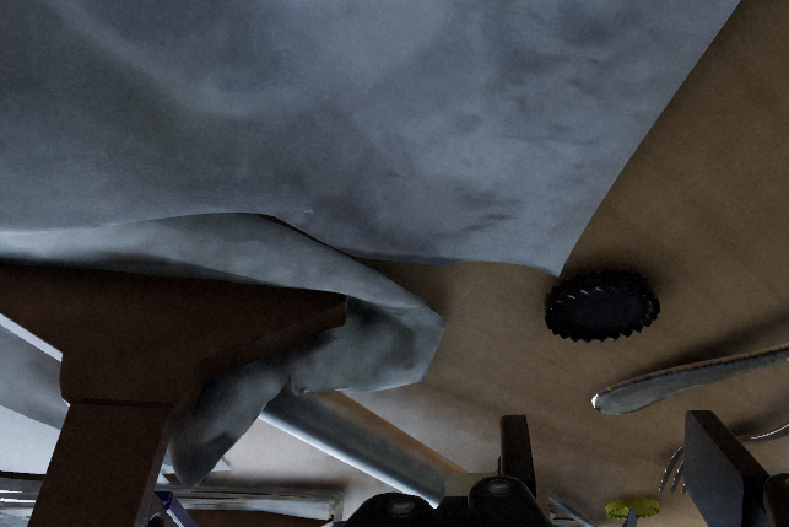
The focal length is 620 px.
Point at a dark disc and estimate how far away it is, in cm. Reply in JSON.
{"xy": [605, 316], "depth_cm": 17.8}
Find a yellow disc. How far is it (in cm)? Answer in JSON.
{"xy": [622, 507], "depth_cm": 37.3}
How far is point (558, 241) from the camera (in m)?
0.152
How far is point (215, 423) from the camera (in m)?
0.160
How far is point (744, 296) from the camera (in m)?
0.180
